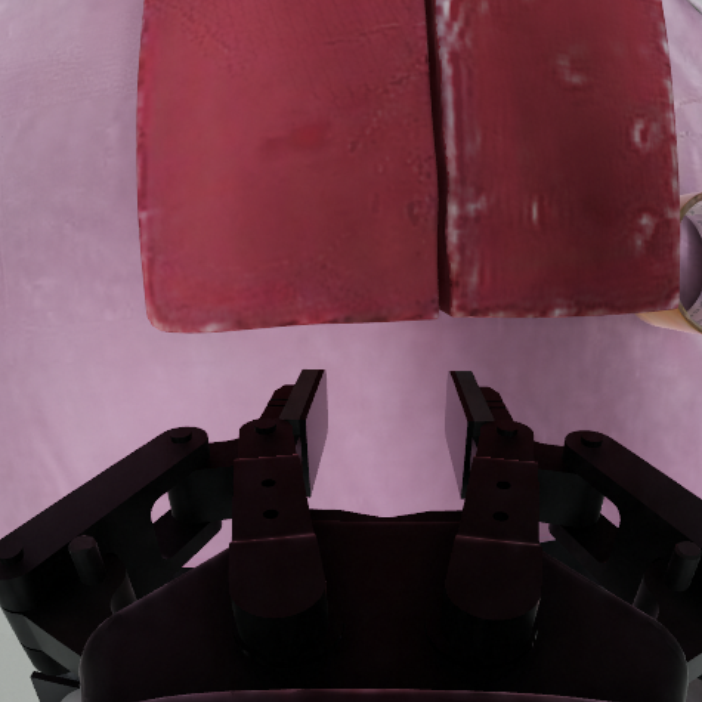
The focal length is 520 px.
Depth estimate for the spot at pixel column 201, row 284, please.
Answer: About 19.4 cm.
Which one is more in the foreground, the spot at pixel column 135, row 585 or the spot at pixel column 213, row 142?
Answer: The spot at pixel column 135, row 585.
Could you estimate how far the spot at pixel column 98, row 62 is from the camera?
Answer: About 27.0 cm.
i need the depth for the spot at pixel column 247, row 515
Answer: About 7.7 cm.
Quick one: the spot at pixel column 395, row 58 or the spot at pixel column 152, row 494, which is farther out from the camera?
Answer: The spot at pixel column 395, row 58.
